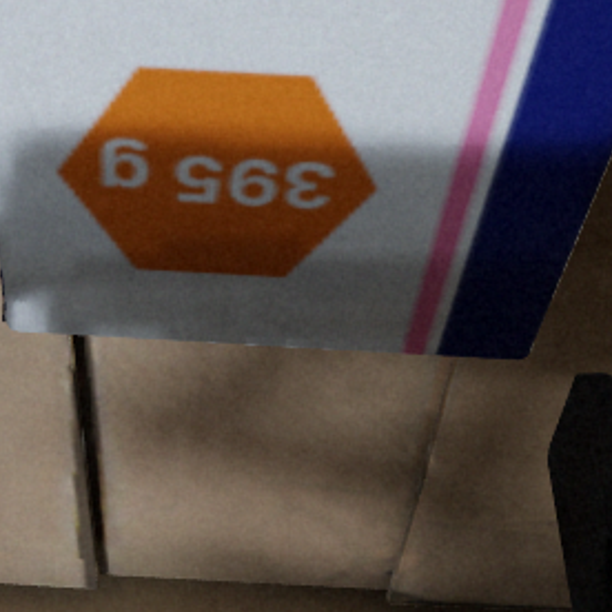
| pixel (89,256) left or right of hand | left |
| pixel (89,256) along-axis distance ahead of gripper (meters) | 0.016 |
